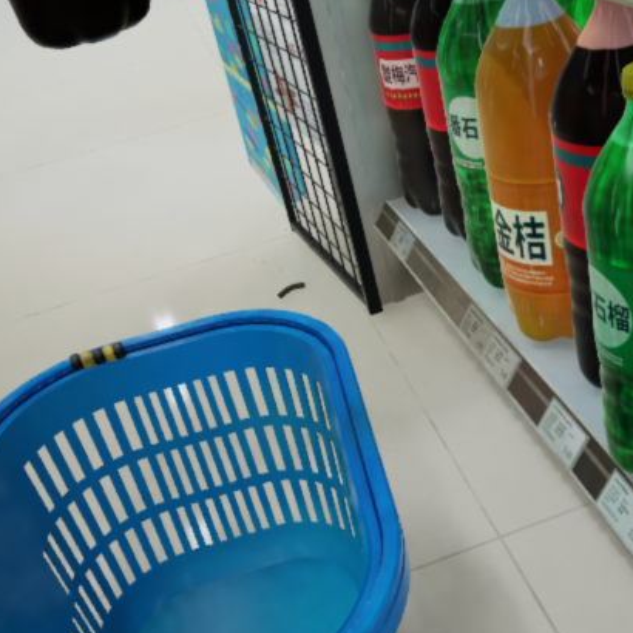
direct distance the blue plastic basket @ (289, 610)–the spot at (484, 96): 19.3 inches
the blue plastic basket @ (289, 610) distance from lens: 32.6 inches
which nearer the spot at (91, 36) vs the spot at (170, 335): the spot at (91, 36)
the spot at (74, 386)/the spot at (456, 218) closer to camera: the spot at (74, 386)
